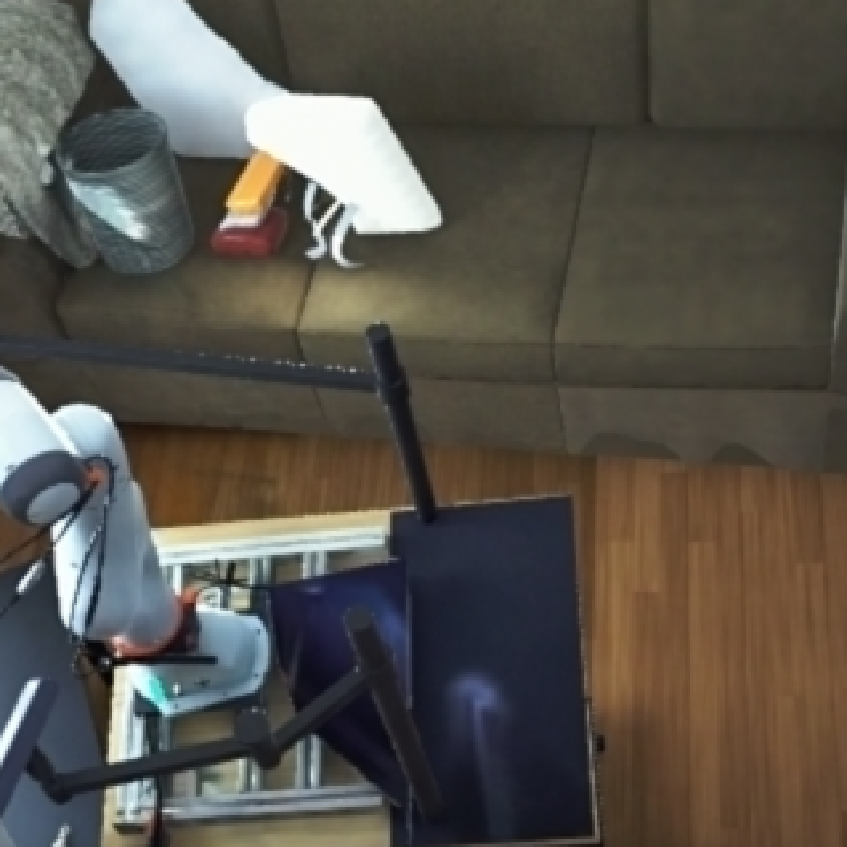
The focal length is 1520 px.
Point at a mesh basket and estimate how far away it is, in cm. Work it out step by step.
Location: (118, 163)
Edges: (97, 114), (170, 265)
Size in pixels = √((170 − 97)² + (265 − 114)²) = 168 px
True size ≈ 34.5 cm
Depth = focal length × true size ÷ size in pixels = 1520 × 34.5 ÷ 168 = 312.1 cm
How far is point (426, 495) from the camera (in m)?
2.450
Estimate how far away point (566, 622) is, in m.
2.388
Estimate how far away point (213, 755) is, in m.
1.788
